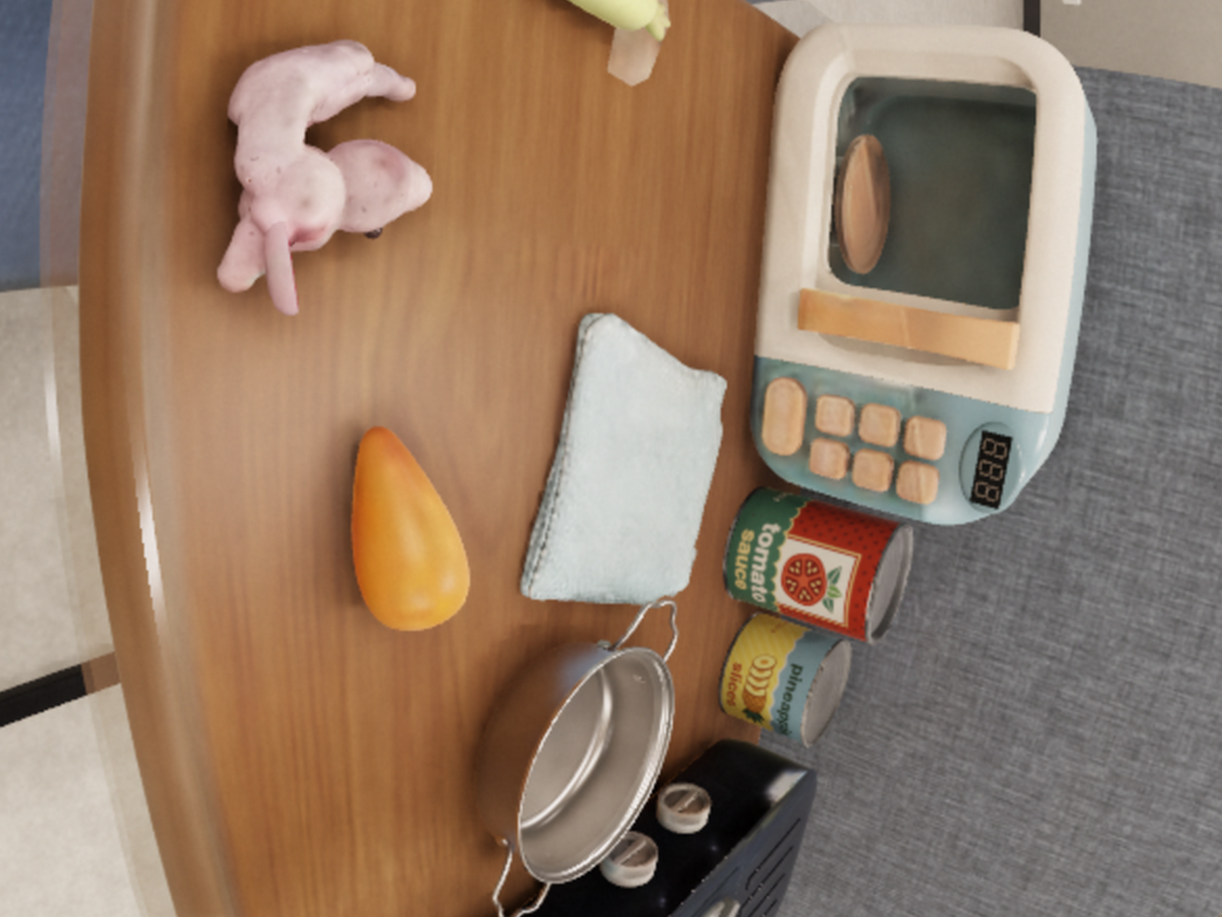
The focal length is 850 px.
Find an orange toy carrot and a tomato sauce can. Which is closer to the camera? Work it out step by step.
Orange toy carrot: at (433, 562), depth ~ 22.6 cm
Tomato sauce can: at (767, 562), depth ~ 42.3 cm
Comparison: 22.6 < 42.3
Answer: orange toy carrot
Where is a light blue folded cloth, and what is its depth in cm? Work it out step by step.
Pixel: (627, 425)
Opposite edges: (599, 603), (659, 347)
Span in the image = sqrt((659 - 599)**2 + (603 - 347)**2) = 263 px
Real span ~ 10.6 cm
Depth = focal length * real span / span in the image = 850 * 10.6 / 263 = 34.3 cm
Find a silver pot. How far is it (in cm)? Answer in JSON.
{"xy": [573, 757], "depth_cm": 37.4}
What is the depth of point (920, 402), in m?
0.35
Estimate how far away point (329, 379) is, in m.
0.22
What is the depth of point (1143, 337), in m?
0.36
